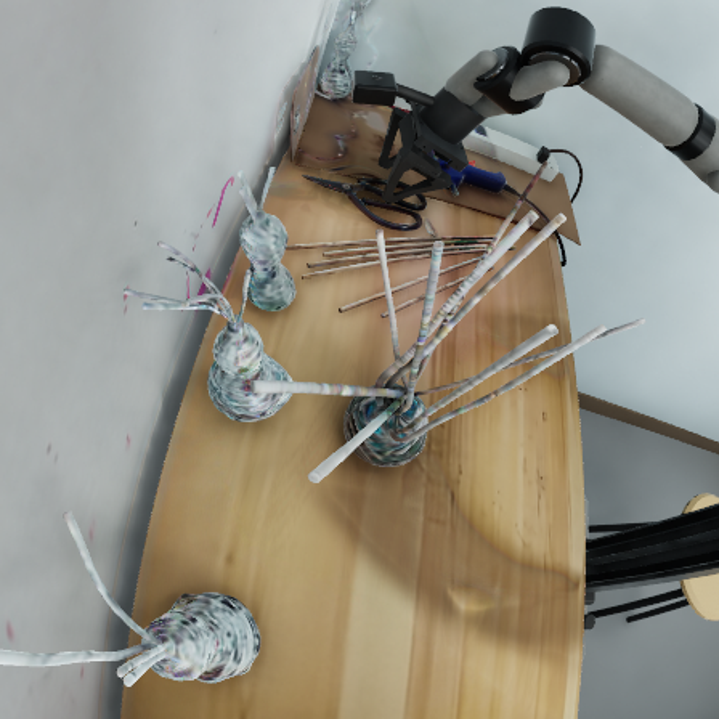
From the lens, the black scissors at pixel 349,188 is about 52.2 cm away.
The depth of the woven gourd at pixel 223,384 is 31.5 cm.
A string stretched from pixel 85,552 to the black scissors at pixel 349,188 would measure 47.3 cm.
